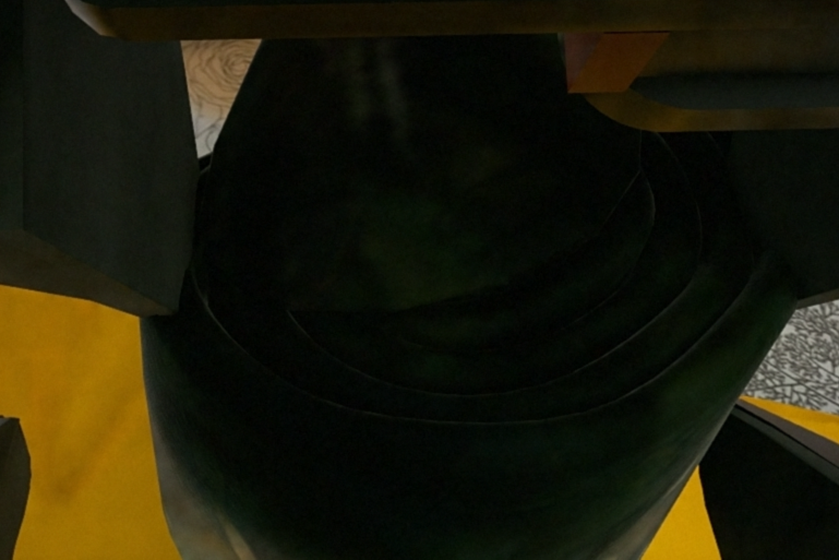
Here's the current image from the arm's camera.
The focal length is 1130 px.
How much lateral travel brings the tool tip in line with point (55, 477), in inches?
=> Roughly 2.9 inches left.
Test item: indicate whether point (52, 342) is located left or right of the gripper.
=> Left, no doubt.
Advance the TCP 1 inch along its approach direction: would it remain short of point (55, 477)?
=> Yes.
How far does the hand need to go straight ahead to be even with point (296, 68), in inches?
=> Approx. 0.8 inches.
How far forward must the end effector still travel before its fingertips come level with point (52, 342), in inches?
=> 4.0 inches ahead.
